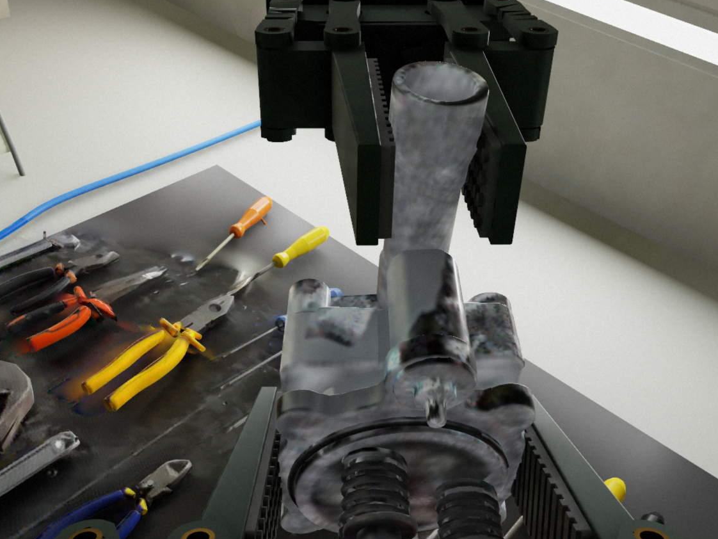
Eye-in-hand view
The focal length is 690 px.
From the camera's point of view, which is nearer: the spot at (390, 150) or the hammer seen at (11, 401)? Reply in plain English.

Between the spot at (390, 150) and the hammer seen at (11, 401), the one more in the foreground is the spot at (390, 150).

Tell me how far into the scene the blue handled pliers seen at (164, 482) sits, measured from the camera. I need it in meters. Reply in plain English.

Relative to the camera, the blue handled pliers seen at (164, 482) sit at a depth of 0.611m.

Estimate the distance from the camera to the blue hose seen at (10, 229). I need it in meters. Reply in plain English.

Along the camera's viewing axis, the blue hose seen at (10, 229) is 0.864m out.

Looking at this photo, what's the depth of the spot at (557, 141) (meters)? Reply in plain English.

From the viewpoint of this photo, the spot at (557, 141) is 1.096m away.

how much further is the spot at (207, 9) than the spot at (432, 491) from the cam
I need it in meters. Reply in plain English.

Along the viewing axis, the spot at (207, 9) lies beyond the spot at (432, 491) by 1.319m.

Let me know the depth of the spot at (409, 468). I need it in meters. Reply in plain English.

The camera sees the spot at (409, 468) at a depth of 0.170m.

distance from camera to the spot at (207, 18) (meters)? Reply in plain English.

From where the picture was taken, the spot at (207, 18) is about 1.514m away.

